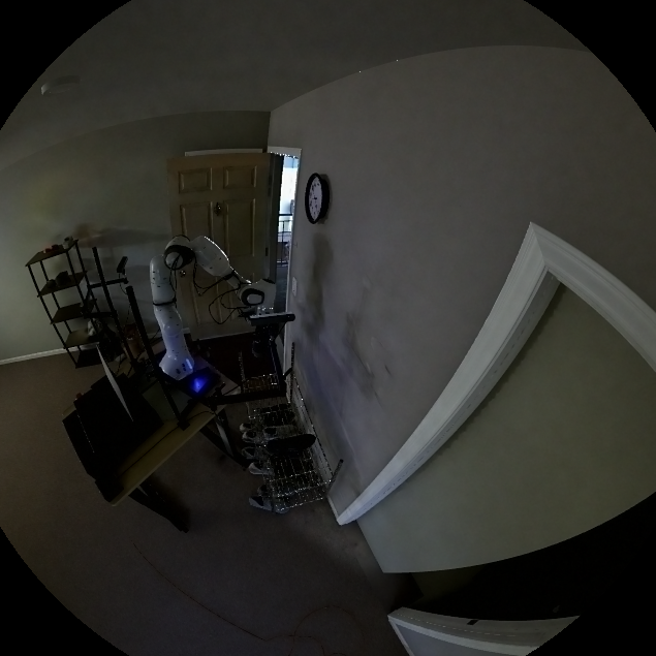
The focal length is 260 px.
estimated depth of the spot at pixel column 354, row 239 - 92.9cm
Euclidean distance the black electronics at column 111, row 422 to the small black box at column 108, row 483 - 28.0cm
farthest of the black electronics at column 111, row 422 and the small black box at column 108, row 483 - the black electronics
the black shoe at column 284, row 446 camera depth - 147.9cm
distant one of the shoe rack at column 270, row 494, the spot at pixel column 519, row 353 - the shoe rack at column 270, row 494
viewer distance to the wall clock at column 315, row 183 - 112.4cm
